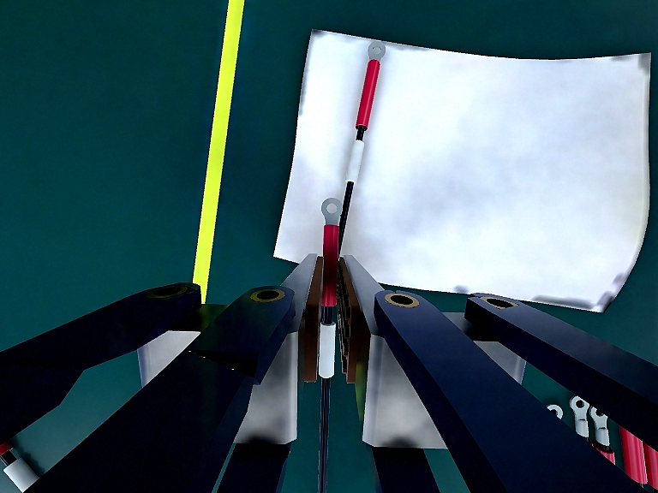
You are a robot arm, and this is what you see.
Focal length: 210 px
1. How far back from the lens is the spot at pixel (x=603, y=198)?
~12.5 centimetres.
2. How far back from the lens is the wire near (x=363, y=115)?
~12.2 centimetres.
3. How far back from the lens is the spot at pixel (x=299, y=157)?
~13.3 centimetres.
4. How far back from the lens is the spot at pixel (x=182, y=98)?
~14.0 centimetres.
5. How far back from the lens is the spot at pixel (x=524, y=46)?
~13.0 centimetres.
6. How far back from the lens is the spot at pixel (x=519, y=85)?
~12.6 centimetres.
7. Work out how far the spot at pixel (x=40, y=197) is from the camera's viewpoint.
~14.6 centimetres.
